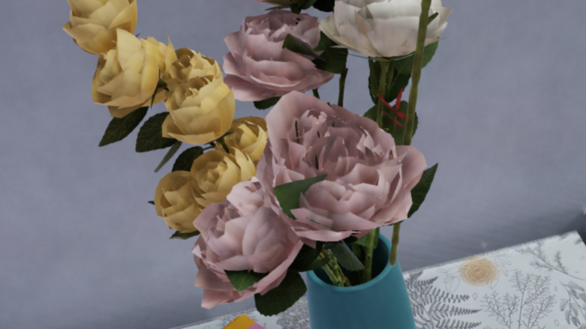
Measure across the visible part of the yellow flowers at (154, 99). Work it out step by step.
Physical span ≈ 9.1 cm
Edges: (99, 143), (210, 57)
Span in the image = √((210 - 99)² + (143 - 57)²) = 140 px
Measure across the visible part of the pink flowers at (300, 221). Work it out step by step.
Physical span ≈ 11.6 cm
Edges: (248, 297), (371, 119)
Span in the image = √((371 - 248)² + (297 - 119)²) = 216 px
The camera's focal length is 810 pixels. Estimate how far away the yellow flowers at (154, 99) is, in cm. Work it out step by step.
Depth = focal length · physical span / span in the image = 810 · 9.1 / 140 = 52.6 cm
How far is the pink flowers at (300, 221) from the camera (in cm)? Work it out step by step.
Depth = focal length · physical span / span in the image = 810 · 11.6 / 216 = 43.5 cm
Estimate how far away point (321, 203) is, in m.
0.405
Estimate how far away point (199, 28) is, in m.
0.693
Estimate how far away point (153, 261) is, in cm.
86.3
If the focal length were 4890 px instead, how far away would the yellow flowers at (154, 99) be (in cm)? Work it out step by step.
Depth = focal length · physical span / span in the image = 4890 · 9.1 / 140 = 317.9 cm
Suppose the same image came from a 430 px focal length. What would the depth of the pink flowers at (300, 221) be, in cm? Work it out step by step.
Depth = focal length · physical span / span in the image = 430 · 11.6 / 216 = 23.1 cm
